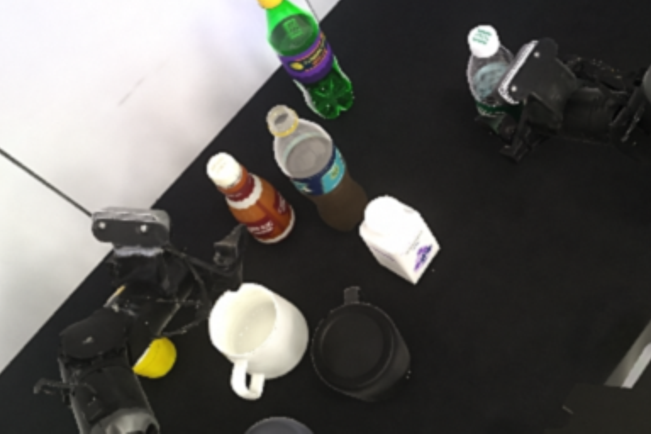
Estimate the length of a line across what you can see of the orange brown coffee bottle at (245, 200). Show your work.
Real size ≈ 5.4 cm
Edges: (233, 213), (265, 180)
Apparent size = √((265 - 233)² + (213 - 180)²) = 46 px
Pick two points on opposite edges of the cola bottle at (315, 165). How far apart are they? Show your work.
Real size ≈ 5.9 cm
Edges: (293, 182), (337, 149)
Apparent size = √((337 - 293)² + (182 - 149)²) = 55 px
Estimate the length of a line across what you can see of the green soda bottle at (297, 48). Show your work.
Real size ≈ 6.1 cm
Edges: (279, 59), (323, 33)
Apparent size = √((323 - 279)² + (59 - 33)²) = 51 px
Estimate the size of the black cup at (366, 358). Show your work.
Real size ≈ 11.7 cm
Edges: (323, 318), (399, 389)
Apparent size = √((399 - 323)² + (389 - 318)²) = 104 px
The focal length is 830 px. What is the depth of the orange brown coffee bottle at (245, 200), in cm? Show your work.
Depth = focal length × real size / apparent size = 830 × 5.4 / 46 = 97.4 cm
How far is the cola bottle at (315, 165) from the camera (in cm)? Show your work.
Depth = focal length × real size / apparent size = 830 × 5.9 / 55 = 89.0 cm
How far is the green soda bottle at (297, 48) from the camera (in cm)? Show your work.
Depth = focal length × real size / apparent size = 830 × 6.1 / 51 = 99.3 cm
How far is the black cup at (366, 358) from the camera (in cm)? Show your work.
Depth = focal length × real size / apparent size = 830 × 11.7 / 104 = 93.4 cm
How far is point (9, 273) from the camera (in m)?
0.999
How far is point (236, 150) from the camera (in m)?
1.130
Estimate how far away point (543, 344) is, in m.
0.898
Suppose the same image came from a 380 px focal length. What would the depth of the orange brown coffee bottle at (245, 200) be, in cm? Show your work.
Depth = focal length × real size / apparent size = 380 × 5.4 / 46 = 44.6 cm
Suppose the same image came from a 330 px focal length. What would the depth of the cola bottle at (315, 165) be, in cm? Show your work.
Depth = focal length × real size / apparent size = 330 × 5.9 / 55 = 35.4 cm
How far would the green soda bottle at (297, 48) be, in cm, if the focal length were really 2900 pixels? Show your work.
Depth = focal length × real size / apparent size = 2900 × 6.1 / 51 = 346.9 cm
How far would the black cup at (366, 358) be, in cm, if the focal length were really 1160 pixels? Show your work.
Depth = focal length × real size / apparent size = 1160 × 11.7 / 104 = 130.5 cm
